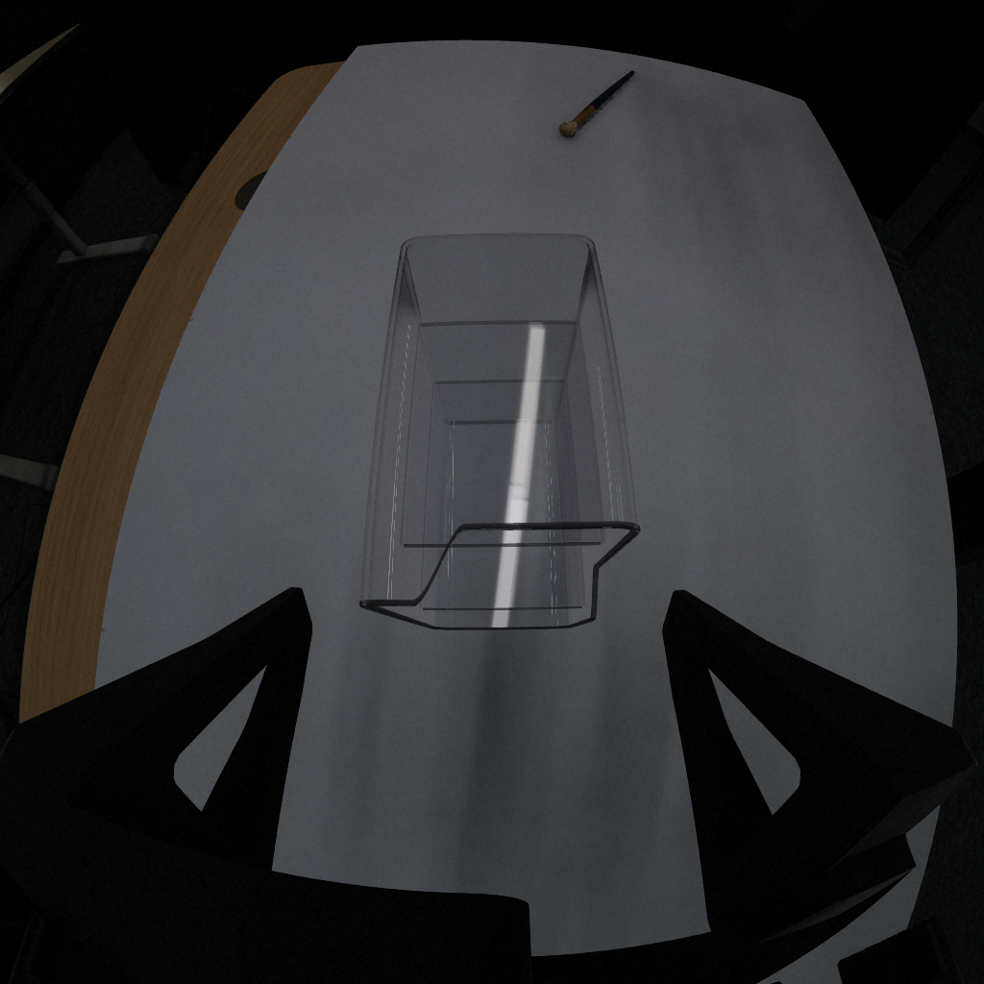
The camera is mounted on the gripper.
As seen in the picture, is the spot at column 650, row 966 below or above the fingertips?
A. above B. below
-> B
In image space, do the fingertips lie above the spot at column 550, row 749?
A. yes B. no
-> A
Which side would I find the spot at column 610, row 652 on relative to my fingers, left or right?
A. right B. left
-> A
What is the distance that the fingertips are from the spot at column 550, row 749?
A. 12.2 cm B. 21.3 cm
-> A
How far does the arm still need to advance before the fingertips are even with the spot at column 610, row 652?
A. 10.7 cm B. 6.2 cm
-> B
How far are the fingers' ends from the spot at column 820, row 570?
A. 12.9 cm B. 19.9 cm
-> B
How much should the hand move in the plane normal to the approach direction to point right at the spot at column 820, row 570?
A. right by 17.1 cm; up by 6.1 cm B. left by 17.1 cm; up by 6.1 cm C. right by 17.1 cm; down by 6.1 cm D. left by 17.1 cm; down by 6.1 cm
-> C
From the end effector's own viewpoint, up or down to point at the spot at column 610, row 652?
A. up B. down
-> B
